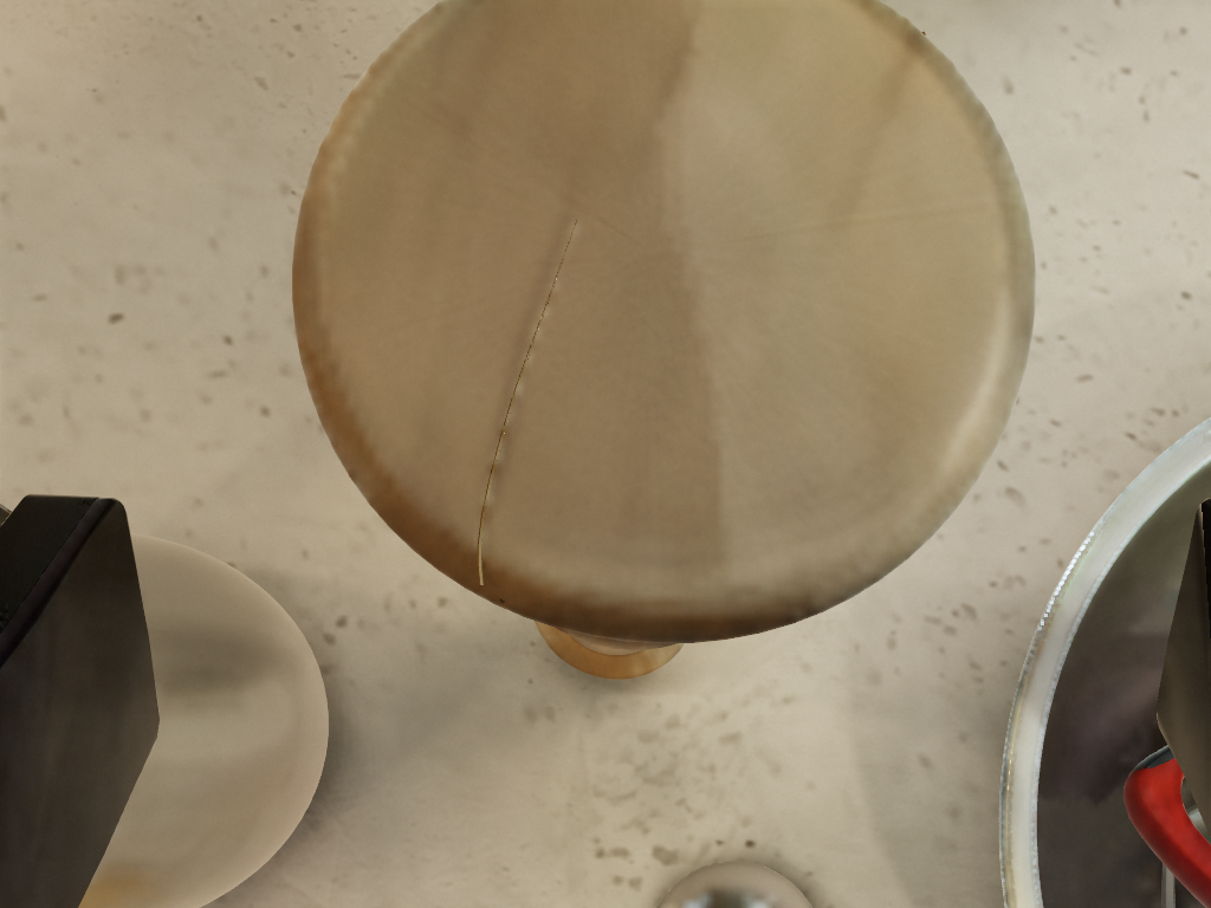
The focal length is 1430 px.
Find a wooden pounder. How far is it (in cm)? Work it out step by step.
Position in the image: (693, 445)
Edges: (297, 339), (1032, 339)
Span in pixels = 1032 − 297 = 735 px
True span ≈ 4.4 cm
Depth = focal length × true span ÷ span in pixels = 1430 × 4.4 ÷ 735 = 8.6 cm
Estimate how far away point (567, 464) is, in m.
0.083
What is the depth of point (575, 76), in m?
0.087
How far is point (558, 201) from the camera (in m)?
0.086
